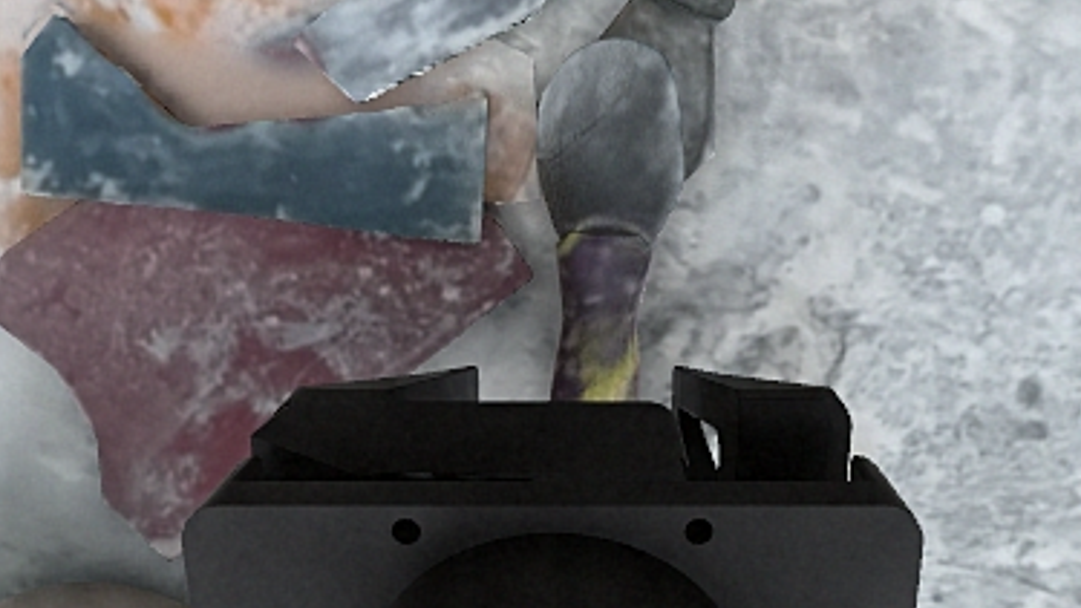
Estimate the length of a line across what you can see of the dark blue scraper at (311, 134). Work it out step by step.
Physical span: about 16.0 cm
Edge pixels: (20, 102), (483, 153)
Span in pixels = sqrt((483 - 20)^2 + (153 - 102)^2) = 466 px
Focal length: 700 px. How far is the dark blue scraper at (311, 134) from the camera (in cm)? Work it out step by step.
Distance = focal length * physical span / span in pixels = 700 * 16.0 / 466 = 24.0 cm
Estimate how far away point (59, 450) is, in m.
0.282
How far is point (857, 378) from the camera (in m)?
0.276
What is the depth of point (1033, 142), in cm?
26.3
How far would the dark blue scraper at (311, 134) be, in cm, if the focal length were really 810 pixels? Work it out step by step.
Distance = focal length * physical span / span in pixels = 810 * 16.0 / 466 = 27.8 cm
